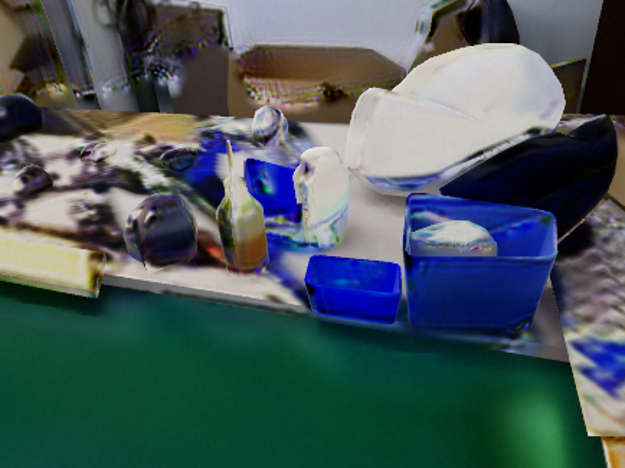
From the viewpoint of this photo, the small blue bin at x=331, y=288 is 60.2 cm away.
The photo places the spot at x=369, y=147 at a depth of 72.8 cm.
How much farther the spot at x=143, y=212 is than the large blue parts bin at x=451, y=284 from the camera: 12.4 cm.
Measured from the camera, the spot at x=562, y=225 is 65.5 cm away.
